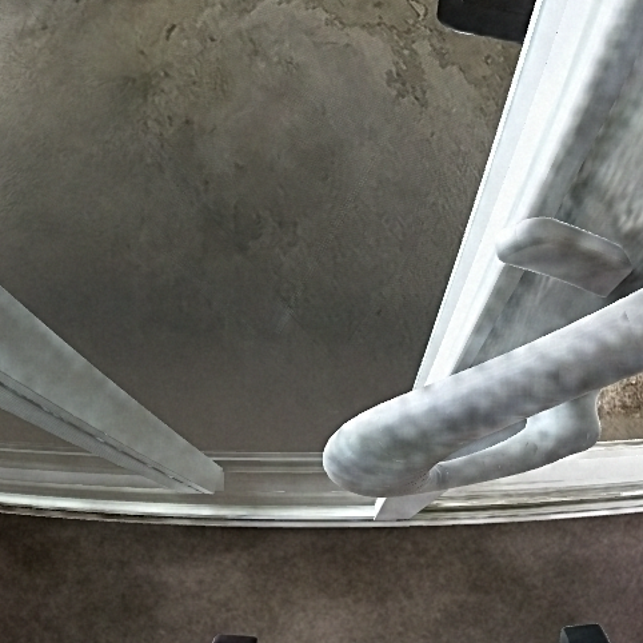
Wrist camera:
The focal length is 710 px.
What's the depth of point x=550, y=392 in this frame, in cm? 7.8 cm
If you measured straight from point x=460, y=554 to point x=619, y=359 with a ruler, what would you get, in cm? 110.1 cm
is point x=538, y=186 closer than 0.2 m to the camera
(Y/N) Y
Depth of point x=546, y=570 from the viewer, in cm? 107.2 cm
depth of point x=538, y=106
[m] 0.120 m
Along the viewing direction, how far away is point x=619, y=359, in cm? 7.3 cm
